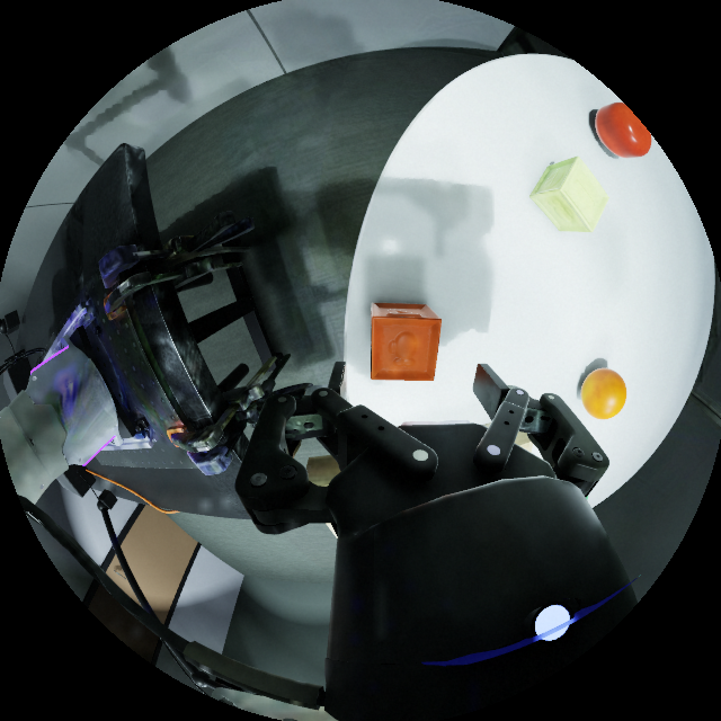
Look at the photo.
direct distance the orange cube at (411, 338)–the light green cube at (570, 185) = 8.2in
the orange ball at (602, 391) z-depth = 8.4in
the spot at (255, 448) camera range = 3.1in
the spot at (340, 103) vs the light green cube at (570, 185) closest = the light green cube at (570, 185)
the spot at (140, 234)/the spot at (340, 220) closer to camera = the spot at (140, 234)
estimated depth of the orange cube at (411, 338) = 7.6in
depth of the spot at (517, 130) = 5.8in
